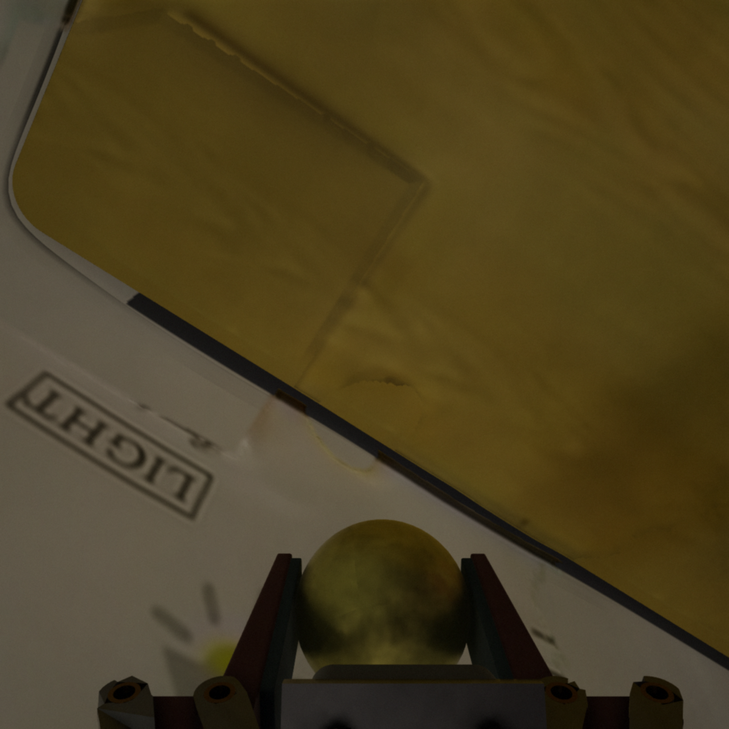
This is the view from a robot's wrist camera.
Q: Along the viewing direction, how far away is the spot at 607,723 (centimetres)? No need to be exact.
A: 12 cm
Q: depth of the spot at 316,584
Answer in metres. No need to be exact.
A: 0.17 m
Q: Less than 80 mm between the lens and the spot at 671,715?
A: nope
